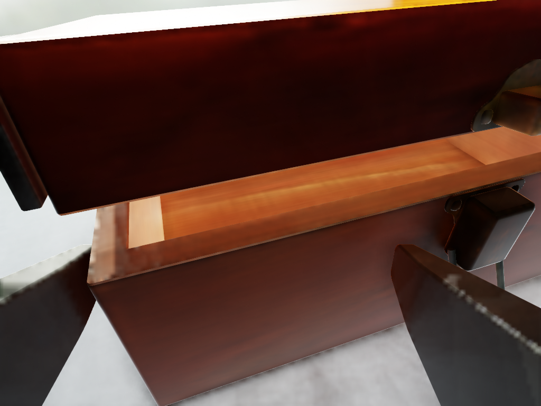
1. How far am I from pixel column 506, row 80, measured at the fingertips in centimetres? Format: JSON
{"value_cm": 7.6}
2. How far am I from pixel column 166, row 213, measured at the fingertips in centimetres? Format: JSON
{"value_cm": 10.5}
3. How far am I from pixel column 73, row 355, measured at the fingertips in centimetres? Format: JSON
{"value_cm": 9.0}
